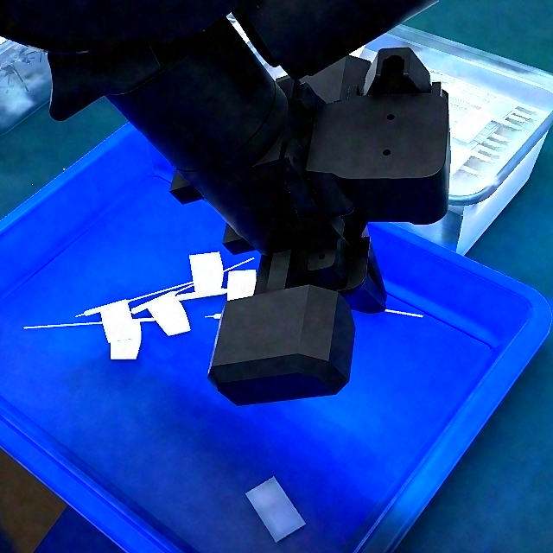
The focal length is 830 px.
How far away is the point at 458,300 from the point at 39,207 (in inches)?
10.04

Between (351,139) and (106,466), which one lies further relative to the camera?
(106,466)

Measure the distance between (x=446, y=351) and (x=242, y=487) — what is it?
0.129m

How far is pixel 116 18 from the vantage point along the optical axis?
27.5 cm

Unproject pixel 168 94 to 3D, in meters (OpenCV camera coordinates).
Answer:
(-0.040, -0.068, 0.310)

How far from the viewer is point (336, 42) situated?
305 mm

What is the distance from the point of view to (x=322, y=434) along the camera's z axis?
0.415 m

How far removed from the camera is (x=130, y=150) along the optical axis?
1.788ft

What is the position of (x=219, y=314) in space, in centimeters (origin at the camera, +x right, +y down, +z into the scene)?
(-3.2, 2.2, 47.0)

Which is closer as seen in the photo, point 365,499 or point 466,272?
point 365,499

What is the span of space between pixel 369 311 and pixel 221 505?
13.2 cm

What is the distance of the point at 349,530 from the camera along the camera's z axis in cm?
38.1

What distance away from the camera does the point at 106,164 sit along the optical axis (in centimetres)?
53.4

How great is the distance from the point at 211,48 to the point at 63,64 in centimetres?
5.6

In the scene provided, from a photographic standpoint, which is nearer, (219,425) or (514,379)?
(514,379)

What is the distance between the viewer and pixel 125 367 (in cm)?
45.5

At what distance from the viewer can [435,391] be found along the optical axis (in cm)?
42.4
